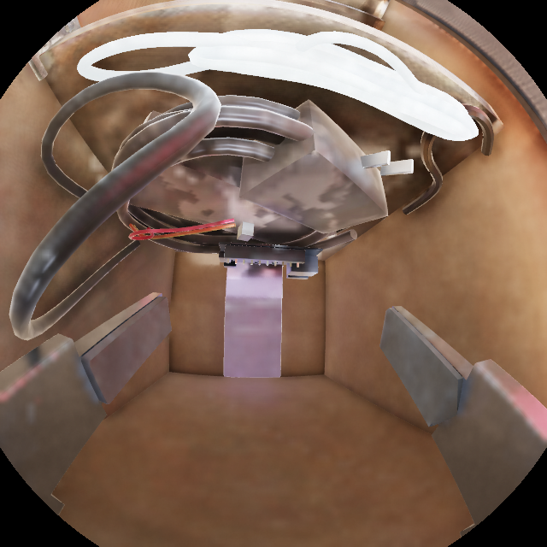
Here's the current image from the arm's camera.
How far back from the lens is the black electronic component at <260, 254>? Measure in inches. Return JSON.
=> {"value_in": 5.5}
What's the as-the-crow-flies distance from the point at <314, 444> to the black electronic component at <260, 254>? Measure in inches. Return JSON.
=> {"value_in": 4.9}
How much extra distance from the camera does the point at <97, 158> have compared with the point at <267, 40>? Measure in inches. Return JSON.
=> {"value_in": 2.2}
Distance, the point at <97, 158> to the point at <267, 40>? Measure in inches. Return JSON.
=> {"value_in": 4.6}
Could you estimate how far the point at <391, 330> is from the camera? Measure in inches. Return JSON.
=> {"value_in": 2.7}
